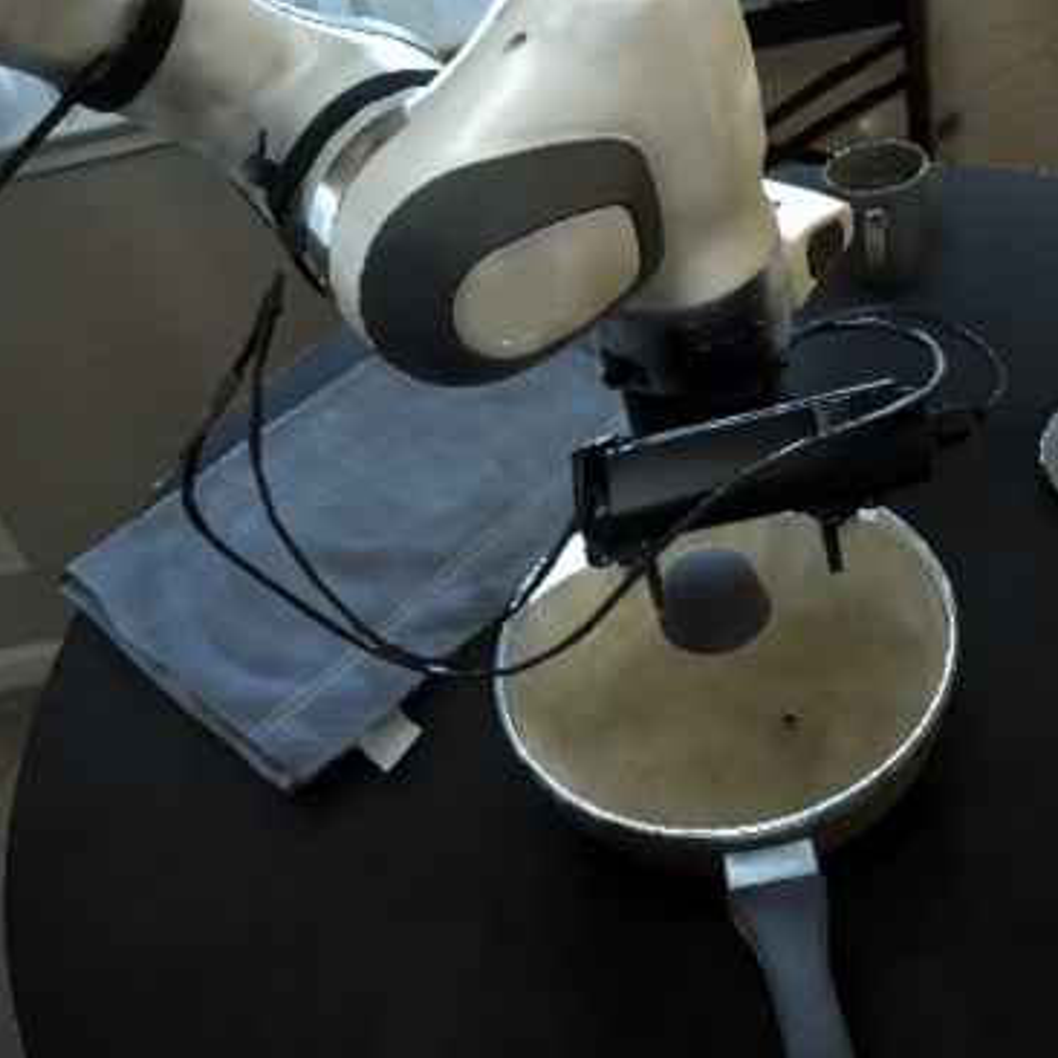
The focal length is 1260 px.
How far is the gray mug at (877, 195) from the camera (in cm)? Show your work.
True size ≈ 13.2 cm
Opposite edges: (877, 141), (877, 294)
Size in pixels = 294 - 141 = 153 px
Depth = focal length * true size / size in pixels = 1260 * 13.2 / 153 = 108.7 cm
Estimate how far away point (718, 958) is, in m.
0.652
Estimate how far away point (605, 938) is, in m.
0.674
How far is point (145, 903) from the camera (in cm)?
75.2
